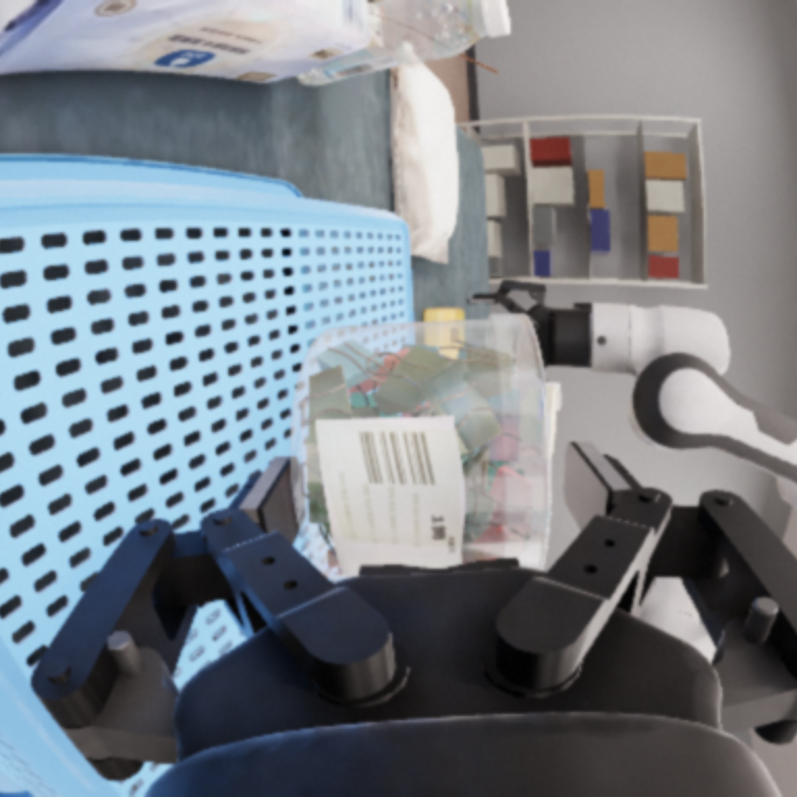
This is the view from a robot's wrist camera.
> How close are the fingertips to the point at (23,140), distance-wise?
21.8 cm
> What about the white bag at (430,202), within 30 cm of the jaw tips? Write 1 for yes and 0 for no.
0
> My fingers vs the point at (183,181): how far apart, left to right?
13.4 cm left
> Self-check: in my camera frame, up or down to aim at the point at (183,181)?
up
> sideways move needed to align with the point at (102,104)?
15.7 cm left
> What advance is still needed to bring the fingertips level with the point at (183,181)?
10.3 cm
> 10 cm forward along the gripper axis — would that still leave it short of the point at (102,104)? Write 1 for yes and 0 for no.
0
